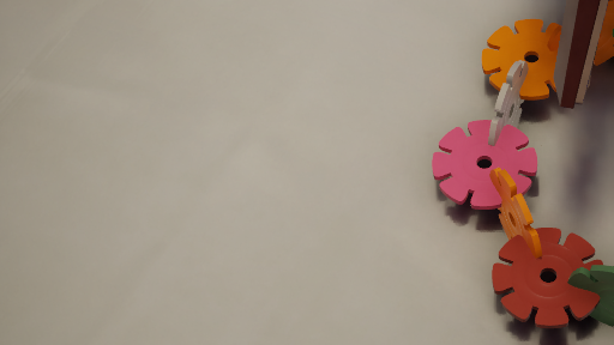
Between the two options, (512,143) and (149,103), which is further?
(149,103)

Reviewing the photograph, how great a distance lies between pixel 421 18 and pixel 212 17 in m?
0.078

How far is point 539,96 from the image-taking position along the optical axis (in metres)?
0.402

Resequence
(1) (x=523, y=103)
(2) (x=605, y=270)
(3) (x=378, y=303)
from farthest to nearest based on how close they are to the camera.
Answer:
(1) (x=523, y=103) → (3) (x=378, y=303) → (2) (x=605, y=270)

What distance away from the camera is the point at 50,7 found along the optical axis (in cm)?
47.9

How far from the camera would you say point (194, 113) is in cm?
44.1

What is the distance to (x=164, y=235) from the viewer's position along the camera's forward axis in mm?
414

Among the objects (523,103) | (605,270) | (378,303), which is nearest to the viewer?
(605,270)

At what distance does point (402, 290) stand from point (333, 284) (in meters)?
0.022

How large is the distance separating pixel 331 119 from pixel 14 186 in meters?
0.113

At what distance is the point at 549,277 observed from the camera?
0.385 metres

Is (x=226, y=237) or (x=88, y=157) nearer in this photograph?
(x=226, y=237)

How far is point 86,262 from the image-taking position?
412 millimetres

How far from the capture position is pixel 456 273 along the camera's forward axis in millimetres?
390

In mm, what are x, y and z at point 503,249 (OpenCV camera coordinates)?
(59, 23, 373)

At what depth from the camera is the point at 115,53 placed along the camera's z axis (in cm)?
46.2

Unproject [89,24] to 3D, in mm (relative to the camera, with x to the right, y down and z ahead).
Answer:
(-83, -56, 472)

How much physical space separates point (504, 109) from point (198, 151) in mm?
108

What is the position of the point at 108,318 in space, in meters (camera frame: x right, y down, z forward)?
(-0.064, 0.047, 0.399)

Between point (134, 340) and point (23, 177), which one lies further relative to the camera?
point (23, 177)

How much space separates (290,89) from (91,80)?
0.075 metres

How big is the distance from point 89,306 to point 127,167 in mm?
54

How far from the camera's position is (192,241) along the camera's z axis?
41.1 centimetres
